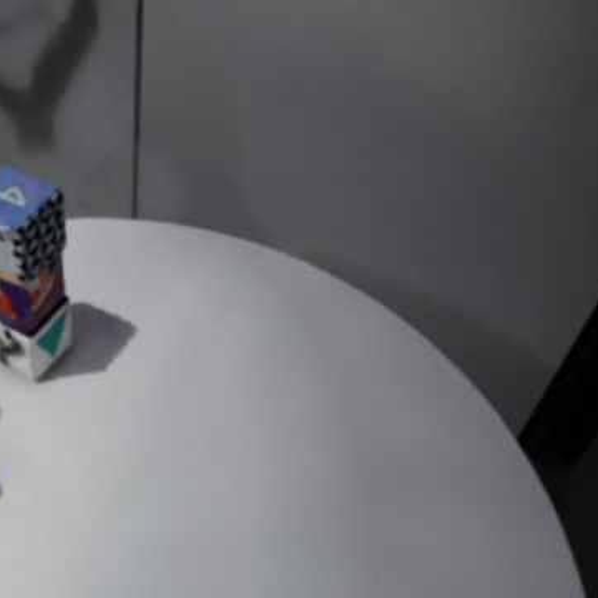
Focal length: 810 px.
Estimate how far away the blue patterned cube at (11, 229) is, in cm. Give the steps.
Real span ≈ 11.3 cm
Edge pixels: (11, 169), (11, 278)
Span in pixels = 278 - 169 = 109 px
Depth = focal length * real span / span in pixels = 810 * 11.3 / 109 = 84.0 cm
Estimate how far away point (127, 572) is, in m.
0.789
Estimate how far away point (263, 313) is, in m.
1.050
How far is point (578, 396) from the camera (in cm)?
165.0
